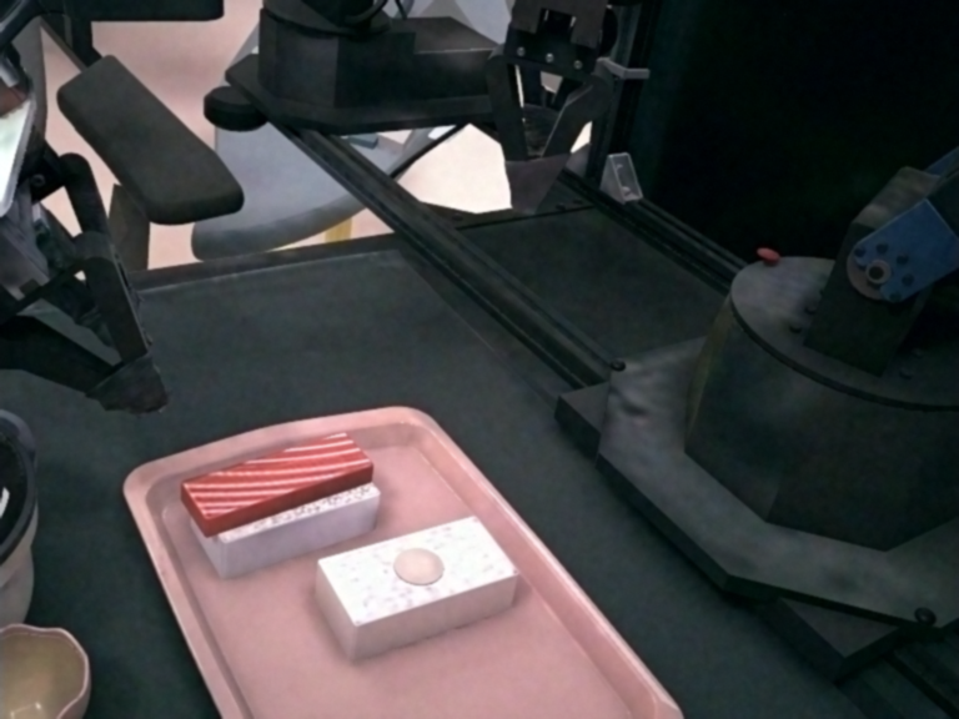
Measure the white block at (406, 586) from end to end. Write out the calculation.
Physical size: about 7.5 cm
Opposite edges: (324, 614), (505, 554)
Size in pixels = sqrt((505 - 324)^2 + (614 - 554)^2) = 191 px
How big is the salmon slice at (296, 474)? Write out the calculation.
Physical size: about 7.6 cm
Opposite edges: (188, 511), (363, 453)
Size in pixels = sqrt((363 - 188)^2 + (511 - 453)^2) = 184 px
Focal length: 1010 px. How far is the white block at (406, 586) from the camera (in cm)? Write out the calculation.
Distance from the camera = focal length * physical size / size in pixels = 1010 * 7.5 / 191 = 39.7 cm
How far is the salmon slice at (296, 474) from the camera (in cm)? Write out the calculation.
Distance from the camera = focal length * physical size / size in pixels = 1010 * 7.6 / 184 = 41.7 cm
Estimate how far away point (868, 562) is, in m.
0.429
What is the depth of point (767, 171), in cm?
66.2
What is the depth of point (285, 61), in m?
0.777
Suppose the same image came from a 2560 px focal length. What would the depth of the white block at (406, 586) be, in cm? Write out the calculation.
Distance from the camera = focal length * physical size / size in pixels = 2560 * 7.5 / 191 = 100.5 cm
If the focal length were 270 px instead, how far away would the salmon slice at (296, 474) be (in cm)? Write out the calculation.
Distance from the camera = focal length * physical size / size in pixels = 270 * 7.6 / 184 = 11.2 cm
